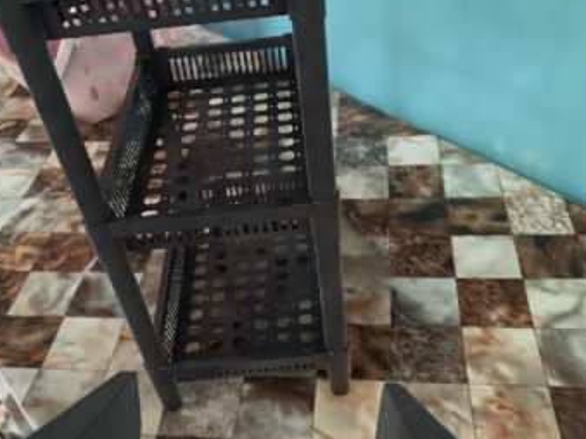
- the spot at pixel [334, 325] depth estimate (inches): 19.0
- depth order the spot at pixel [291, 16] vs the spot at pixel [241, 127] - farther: spot at pixel [241, 127]
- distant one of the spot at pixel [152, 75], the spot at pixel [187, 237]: spot at pixel [152, 75]
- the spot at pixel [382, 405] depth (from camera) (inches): 4.2
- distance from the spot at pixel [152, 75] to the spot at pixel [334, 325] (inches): 11.7
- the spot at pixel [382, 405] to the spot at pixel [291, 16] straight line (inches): 10.4
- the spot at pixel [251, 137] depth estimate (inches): 21.2
